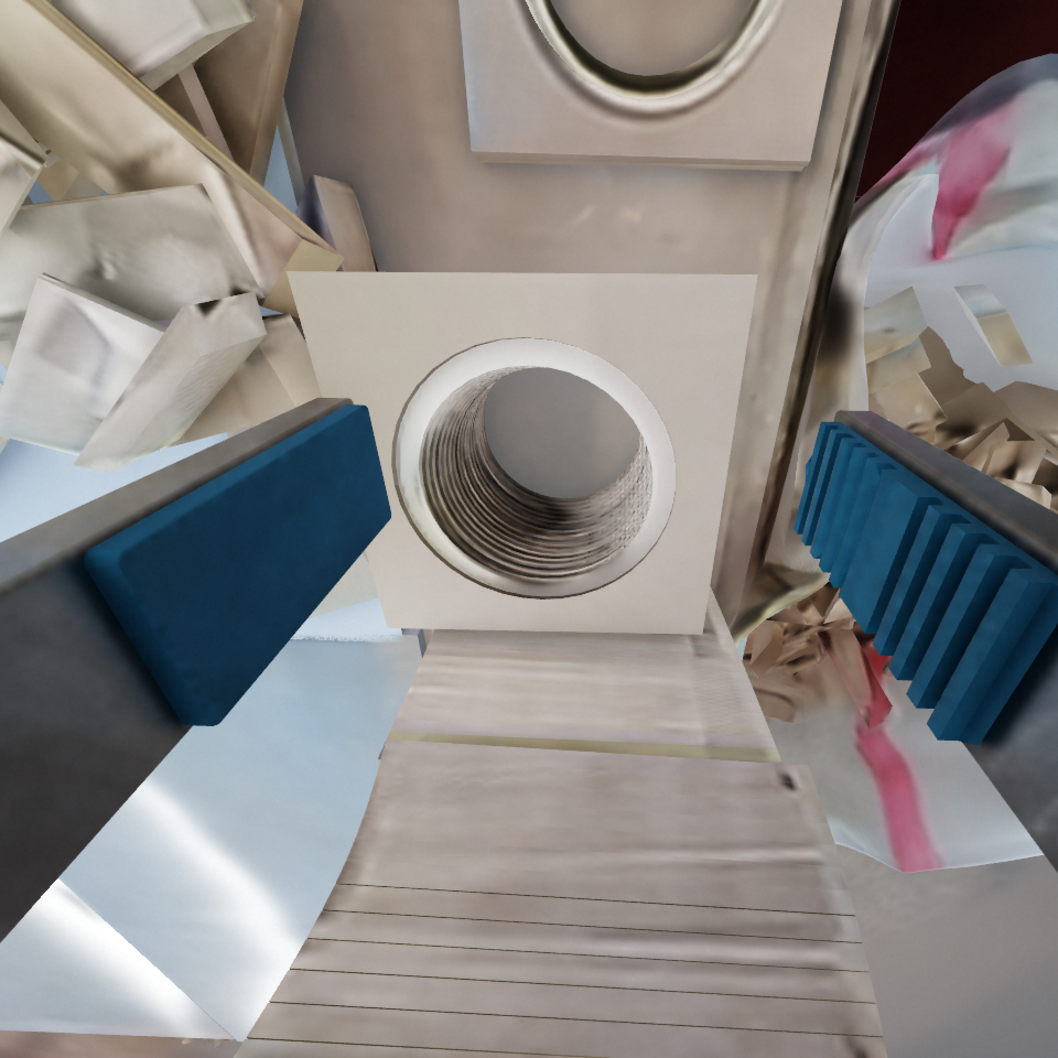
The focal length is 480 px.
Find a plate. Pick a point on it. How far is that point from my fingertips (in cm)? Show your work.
Where the fingertips would meet: pixel (592, 468), depth: about 8.4 cm
Plate: pixel (537, 117), depth: about 16.9 cm
Ahead = object depth - fingertip depth = 16.9 - 8.4 = 8.5 cm
Right of the fingertips: about -2.0 cm
Down from the fingertips: about -13.6 cm
Total distance = sqrt(ahead^2 + right^2 + down^2) = sqrt(8.5^2 + (-2.0)^2 + (-13.6)^2) = 16.2 cm
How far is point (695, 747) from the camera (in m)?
0.15
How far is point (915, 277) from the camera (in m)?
0.26
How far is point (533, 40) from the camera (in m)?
0.16
